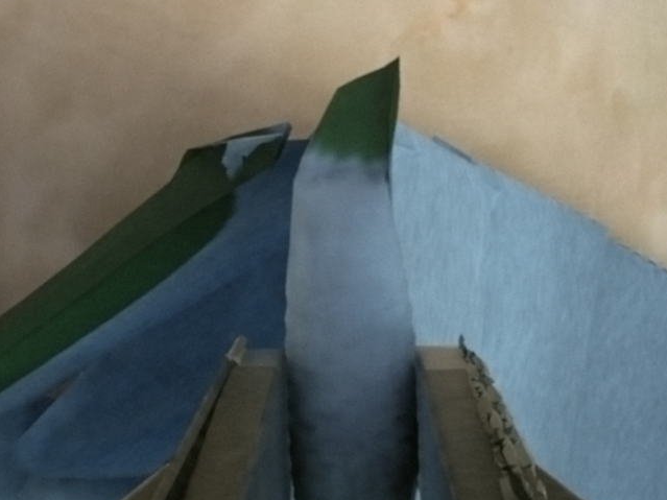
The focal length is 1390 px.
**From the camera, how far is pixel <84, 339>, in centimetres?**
21.0

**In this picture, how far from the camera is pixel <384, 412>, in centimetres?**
13.6

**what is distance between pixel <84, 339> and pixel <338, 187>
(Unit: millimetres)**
76

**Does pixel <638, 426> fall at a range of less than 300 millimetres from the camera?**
nope

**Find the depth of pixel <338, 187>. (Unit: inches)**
5.8

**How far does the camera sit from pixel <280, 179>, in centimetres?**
17.6

